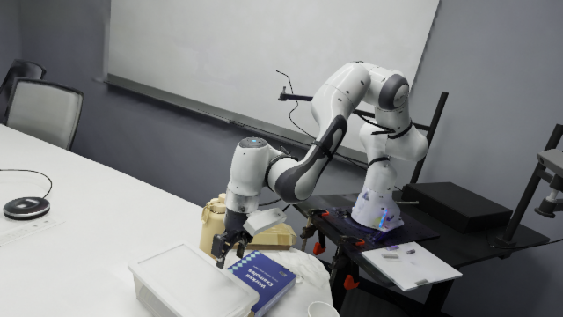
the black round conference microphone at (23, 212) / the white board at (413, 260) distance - 1.38 metres.
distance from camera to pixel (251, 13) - 2.24 metres.
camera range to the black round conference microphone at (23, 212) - 1.17 metres.
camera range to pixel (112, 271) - 1.04 metres.
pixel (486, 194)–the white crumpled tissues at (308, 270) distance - 1.29 metres.
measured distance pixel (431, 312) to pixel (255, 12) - 2.18 metres.
